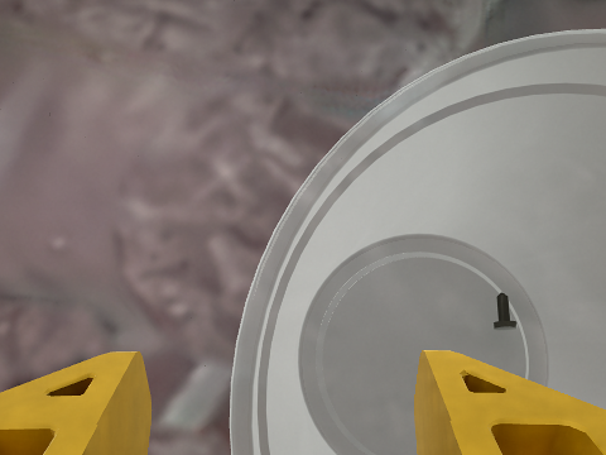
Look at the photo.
- the screw @ (504,300) camera depth: 216 millimeters.
- the spot at (510,406) camera distance: 78 millimeters.
- the spot at (325,110) to the screw @ (504,300) straight line: 89 millimeters.
